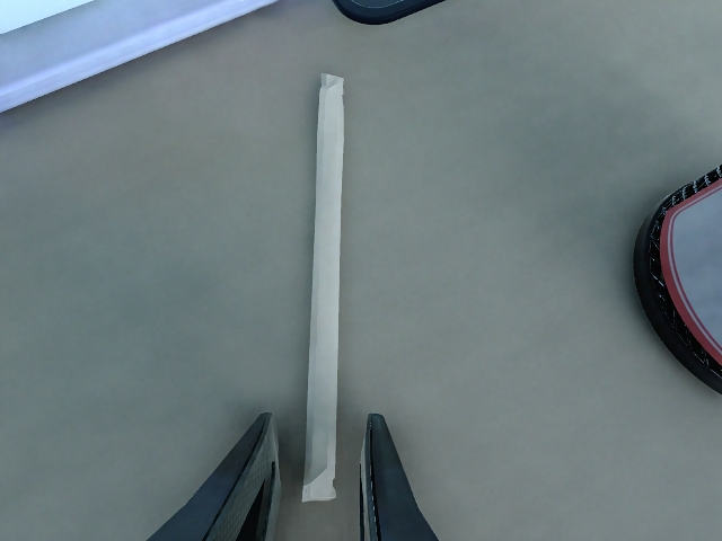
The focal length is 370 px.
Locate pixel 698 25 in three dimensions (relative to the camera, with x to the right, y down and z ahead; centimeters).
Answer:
(15.2, -11.0, 16.7)

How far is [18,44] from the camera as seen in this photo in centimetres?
15.2

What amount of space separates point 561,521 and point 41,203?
20.1 centimetres

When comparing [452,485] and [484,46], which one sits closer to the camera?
[452,485]

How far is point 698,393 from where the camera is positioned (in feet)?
0.383

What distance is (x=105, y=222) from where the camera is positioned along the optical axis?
0.134m

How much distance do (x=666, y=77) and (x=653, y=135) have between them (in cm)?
3.3

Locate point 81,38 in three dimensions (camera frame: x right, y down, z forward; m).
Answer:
(-0.115, -0.096, 0.153)

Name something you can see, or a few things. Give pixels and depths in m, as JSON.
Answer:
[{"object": "paper-wrapped stir stick", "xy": [332, 105], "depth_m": 0.149}]

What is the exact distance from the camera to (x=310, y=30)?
16.4cm

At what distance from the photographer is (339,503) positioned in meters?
0.107

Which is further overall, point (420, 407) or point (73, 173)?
point (73, 173)

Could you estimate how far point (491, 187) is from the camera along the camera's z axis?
14.0cm

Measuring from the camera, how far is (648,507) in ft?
0.350

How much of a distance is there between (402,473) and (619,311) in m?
0.096

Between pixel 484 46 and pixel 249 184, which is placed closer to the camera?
pixel 249 184

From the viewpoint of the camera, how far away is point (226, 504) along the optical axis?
0.228 feet

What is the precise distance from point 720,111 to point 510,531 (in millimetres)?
180
